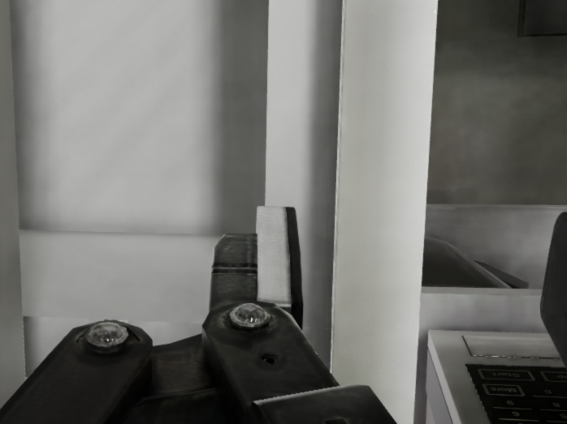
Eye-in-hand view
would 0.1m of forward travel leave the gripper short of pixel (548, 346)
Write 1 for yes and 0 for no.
1
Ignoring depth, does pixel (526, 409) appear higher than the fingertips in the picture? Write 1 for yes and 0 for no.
0.
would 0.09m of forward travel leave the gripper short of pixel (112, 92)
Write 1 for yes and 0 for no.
1
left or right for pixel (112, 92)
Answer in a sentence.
Aligning the TCP with pixel (112, 92) requires a shift to the left.
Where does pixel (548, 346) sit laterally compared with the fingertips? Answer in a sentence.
Laterally, pixel (548, 346) lies away from the gripper tips by 6.1in to the right.
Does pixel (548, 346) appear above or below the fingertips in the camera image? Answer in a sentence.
In the camera image, pixel (548, 346) is below the fingertips.
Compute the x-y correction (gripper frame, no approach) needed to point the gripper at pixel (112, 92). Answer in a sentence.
To center pixel (112, 92) on the tool axis, the gripper moves 3.0in to the left and 1.1in down.
